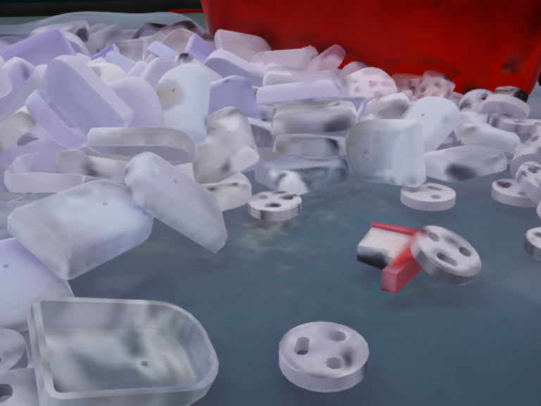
The real-world distance between the white holed disc at (339, 347) and the white half shell at (401, 158) is approximately 91 millimetres.
Measured from the camera, the white half shell at (401, 158) sits behind the white holed disc at (339, 347) by 74 millimetres.
Looking through the camera, the point at (321, 81) is about 204 millimetres away.
